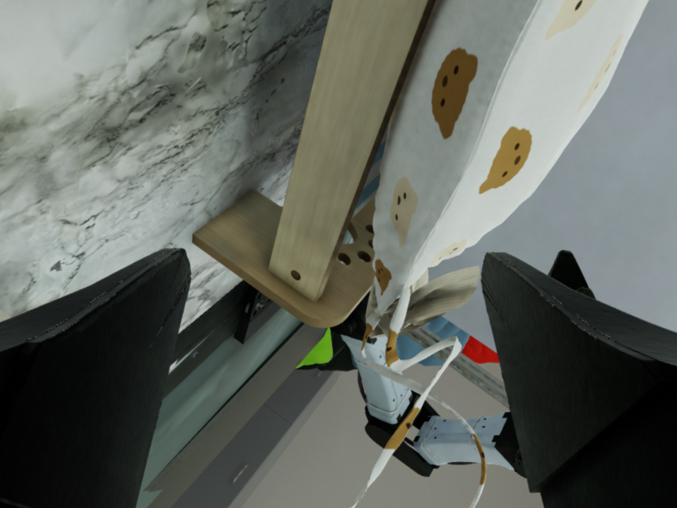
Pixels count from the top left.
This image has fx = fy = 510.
Comparing the large white cushion @ (525, 74) and the surface at (622, 438), the smaller distance from the camera belongs to the surface at (622, 438).
The camera sees the surface at (160, 2) at a depth of 27.1 centimeters.
The distance from the camera to the surface at (288, 189) is 37.3 centimeters.
Of the surface at (241, 419) and the surface at (473, 67), the one in front from the camera's view is the surface at (473, 67).
Between the surface at (25, 463) and the surface at (227, 249), the nearer to the camera turns out to be the surface at (25, 463).
The vector from the surface at (622, 438) to the large white cushion @ (525, 74) has a length of 16.4 centimeters.
